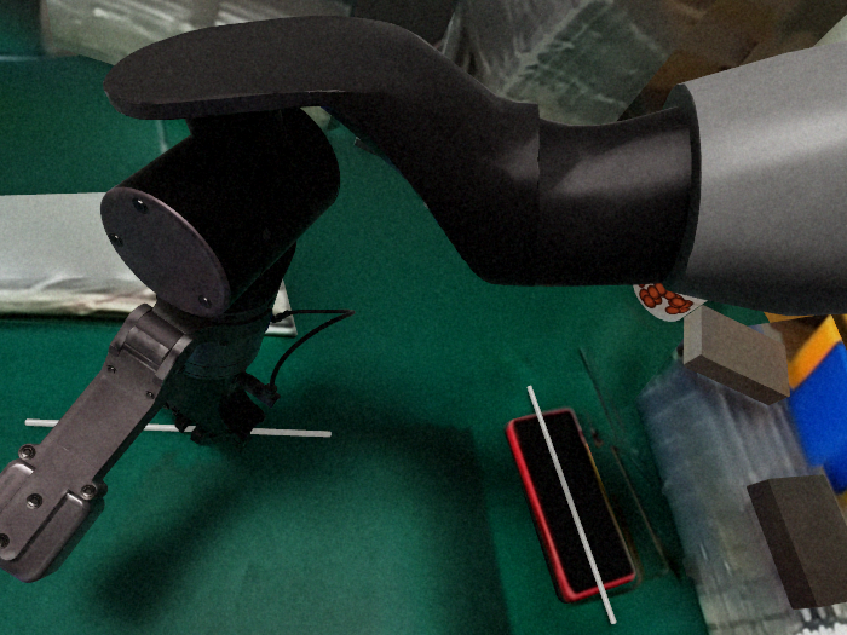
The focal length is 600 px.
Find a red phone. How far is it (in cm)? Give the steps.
Pixel: (548, 519)
Edge pixels: (519, 417), (580, 599)
Size in pixels = √((580 - 519)² + (599 - 417)²) = 192 px
True size ≈ 16.4 cm
Distance = focal length · true size / size in pixels = 600 · 16.4 / 192 = 51.2 cm
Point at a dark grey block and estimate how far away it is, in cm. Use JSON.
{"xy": [806, 532], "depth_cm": 49.2}
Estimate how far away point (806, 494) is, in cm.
51.2
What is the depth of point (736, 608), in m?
0.514
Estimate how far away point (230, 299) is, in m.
0.224
